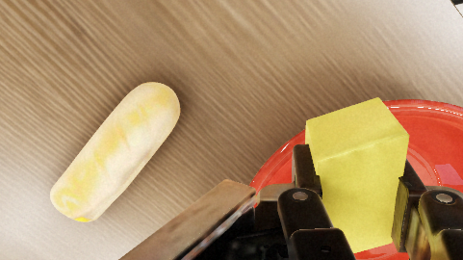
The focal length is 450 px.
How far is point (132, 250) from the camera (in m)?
0.093
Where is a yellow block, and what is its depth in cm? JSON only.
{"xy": [353, 161], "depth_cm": 13.7}
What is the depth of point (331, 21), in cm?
23.4
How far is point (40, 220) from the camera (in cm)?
28.7
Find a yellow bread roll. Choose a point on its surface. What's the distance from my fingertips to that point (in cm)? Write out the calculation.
Where the fingertips would meet: at (343, 168), depth: about 16.9 cm
Yellow bread roll: at (133, 132), depth: about 23.6 cm
Ahead = object depth - fingertip depth = 23.6 - 16.9 = 6.7 cm
Right of the fingertips: about -9.7 cm
Down from the fingertips: about -1.9 cm
Distance = sqrt(ahead^2 + right^2 + down^2) = sqrt(6.7^2 + (-9.7)^2 + (-1.9)^2) = 11.9 cm
